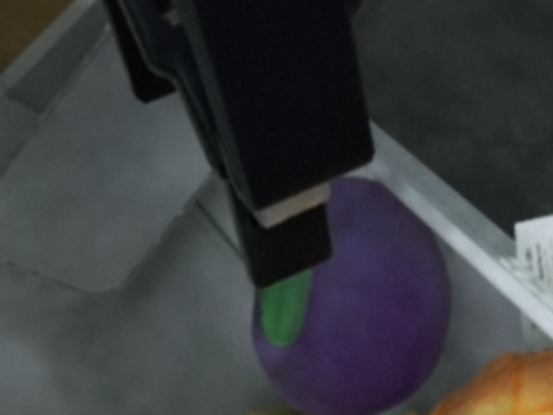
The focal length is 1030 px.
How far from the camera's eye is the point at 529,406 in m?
0.235

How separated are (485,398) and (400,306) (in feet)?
0.222

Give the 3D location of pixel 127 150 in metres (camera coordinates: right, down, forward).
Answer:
(-0.062, -0.024, 0.430)

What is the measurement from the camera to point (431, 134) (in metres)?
1.612

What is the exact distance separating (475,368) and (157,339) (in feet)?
0.534

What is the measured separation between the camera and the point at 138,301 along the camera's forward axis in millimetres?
470

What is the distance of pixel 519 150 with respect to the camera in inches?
58.40

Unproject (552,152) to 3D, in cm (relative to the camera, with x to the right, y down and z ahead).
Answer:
(38.2, -7.6, 144.4)

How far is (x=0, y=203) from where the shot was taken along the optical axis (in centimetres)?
41.4

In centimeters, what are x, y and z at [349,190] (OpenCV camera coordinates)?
(2.4, -0.5, 33.5)

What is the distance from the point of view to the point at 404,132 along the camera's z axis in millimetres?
1653

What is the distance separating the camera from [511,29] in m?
1.584

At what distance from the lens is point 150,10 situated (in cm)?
21.1

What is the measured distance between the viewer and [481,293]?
34.9cm
